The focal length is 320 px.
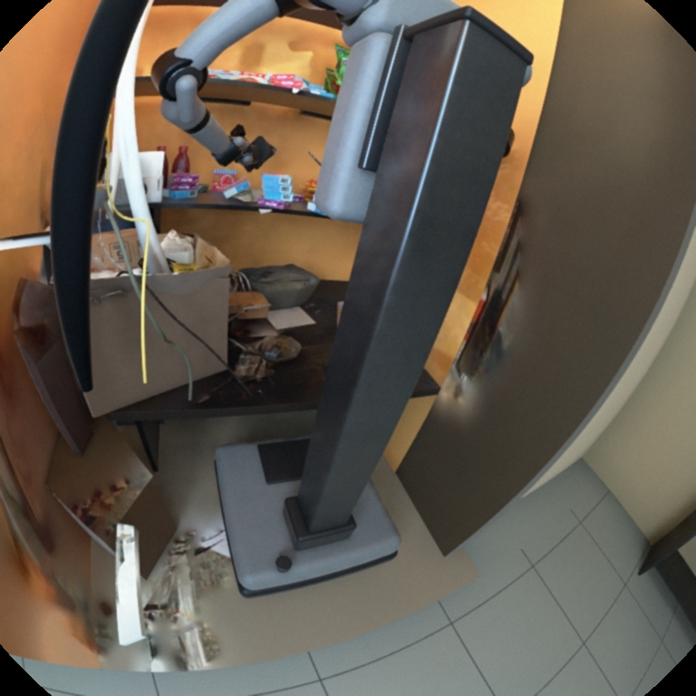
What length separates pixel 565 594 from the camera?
0.767 metres

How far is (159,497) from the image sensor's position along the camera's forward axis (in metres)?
0.659

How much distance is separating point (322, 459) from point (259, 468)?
16.90 inches

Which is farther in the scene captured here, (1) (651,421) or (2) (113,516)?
(1) (651,421)

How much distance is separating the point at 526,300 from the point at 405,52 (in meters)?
0.599

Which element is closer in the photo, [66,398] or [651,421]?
[66,398]

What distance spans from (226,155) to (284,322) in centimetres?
59.8

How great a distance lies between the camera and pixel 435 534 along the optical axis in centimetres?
96.9

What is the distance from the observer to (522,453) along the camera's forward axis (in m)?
0.679

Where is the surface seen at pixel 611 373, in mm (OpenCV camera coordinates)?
(528, 52, 476)

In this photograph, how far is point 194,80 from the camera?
0.324m

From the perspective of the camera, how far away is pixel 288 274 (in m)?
1.112

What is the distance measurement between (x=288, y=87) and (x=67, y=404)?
3.310 ft

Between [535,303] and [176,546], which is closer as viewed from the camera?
[535,303]

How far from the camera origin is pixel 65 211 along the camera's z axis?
258mm

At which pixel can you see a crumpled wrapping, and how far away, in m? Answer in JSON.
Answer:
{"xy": [271, 344], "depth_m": 0.869}

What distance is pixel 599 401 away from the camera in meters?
0.518

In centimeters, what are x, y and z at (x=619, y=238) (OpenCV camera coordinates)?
(53.9, -21.7, 43.5)
